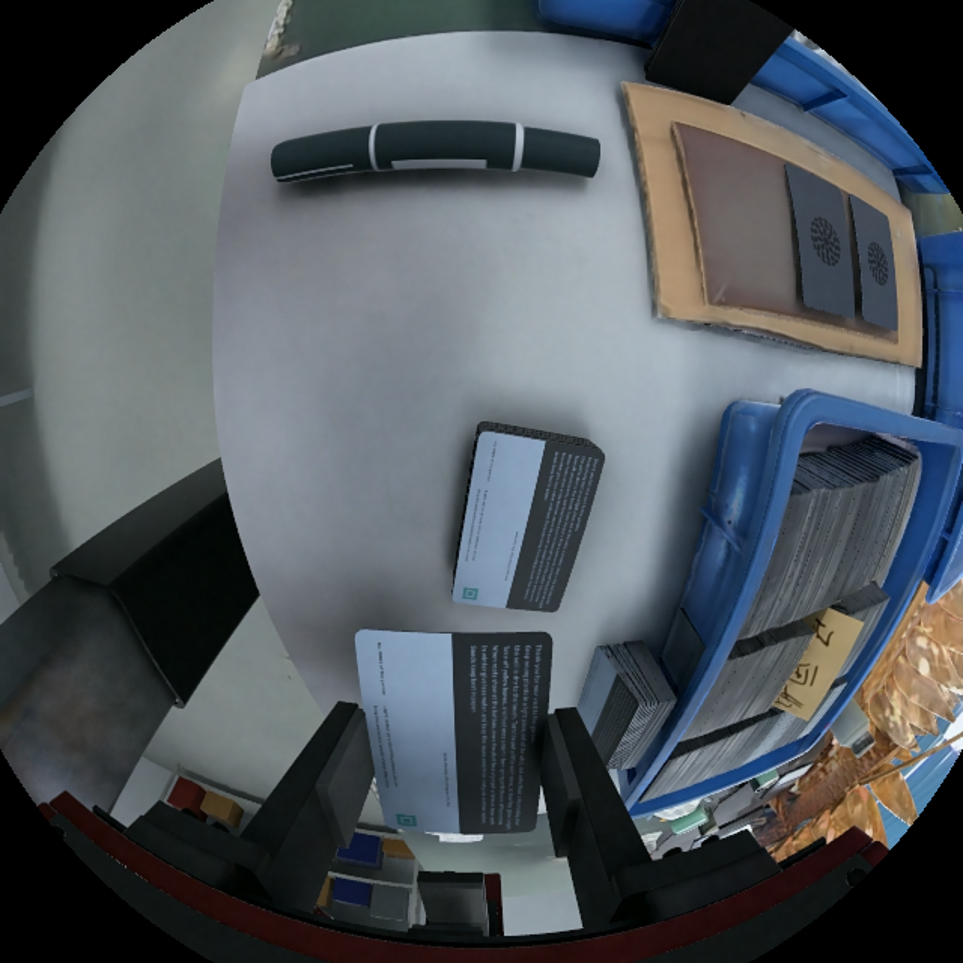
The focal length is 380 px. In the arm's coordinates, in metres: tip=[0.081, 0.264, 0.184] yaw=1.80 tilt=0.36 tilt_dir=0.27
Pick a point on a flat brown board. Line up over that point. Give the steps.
Flat brown board: pixel (751, 256)
Where the gripper would land: (462, 588)
Error right in the picture ≈ 0.143 m
Error up in the picture ≈ 0.169 m
Picture right, in the arm's axes = (cos(yaw), sin(yaw)) = (cos(1.80), sin(1.80)) = (-0.227, 0.974)
Picture up, in the arm's axes = (-sin(yaw), cos(yaw)) = (-0.974, -0.227)
Move = error right × picture right + error up × picture up = 0.143 × (-0.227, 0.974) + 0.169 × (-0.974, -0.227) = (-0.197, 0.101) m
Target = tip + move = (0.081, 0.264) + (-0.197, 0.101) = (-0.116, 0.365) m
Distance to move = √((-0.197)² + 0.101²) = 0.221 m
Lined up before the move (within 0.02 m)? 0.221 ≥ 0.02, so no
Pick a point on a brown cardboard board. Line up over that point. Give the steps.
Brown cardboard board: pixel (677, 279)
Where the gripper would land: (462, 588)
Error right in the picture ≈ 0.099 m
Error up in the picture ≈ 0.147 m
Picture right, in the arm's axes = (cos(yaw), sin(yaw)) = (cos(1.80), sin(1.80)) = (-0.227, 0.974)
Picture up, in the arm's axes = (-sin(yaw), cos(yaw)) = (-0.974, -0.227)
Move = error right × picture right + error up × picture up = 0.099 × (-0.227, 0.974) + 0.147 × (-0.974, -0.227) = (-0.166, 0.063) m
Target = tip + move = (0.081, 0.264) + (-0.166, 0.063) = (-0.085, 0.327) m
Distance to move = √((-0.166)² + 0.063²) = 0.178 m
Lined up before the move (within 0.02 m)? 0.178 ≥ 0.02, so no
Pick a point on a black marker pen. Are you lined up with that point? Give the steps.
Black marker pen: pixel (304, 160)
Where the gripper would land: (462, 588)
Error right in the picture ≈ -0.065 m
Error up in the picture ≈ 0.199 m
Picture right, in the arm's axes = (cos(yaw), sin(yaw)) = (cos(1.80), sin(1.80)) = (-0.227, 0.974)
Picture up, in the arm's axes = (-sin(yaw), cos(yaw)) = (-0.974, -0.227)
Move = error right × picture right + error up × picture up = -0.065 × (-0.227, 0.974) + 0.199 × (-0.974, -0.227) = (-0.179, -0.108) m
Target = tip + move = (0.081, 0.264) + (-0.179, -0.108) = (-0.098, 0.156) m
Distance to move = √((-0.179)² + (-0.108)²) = 0.209 m
Lined up (within 0.02 m)? 0.209 ≥ 0.02, so no
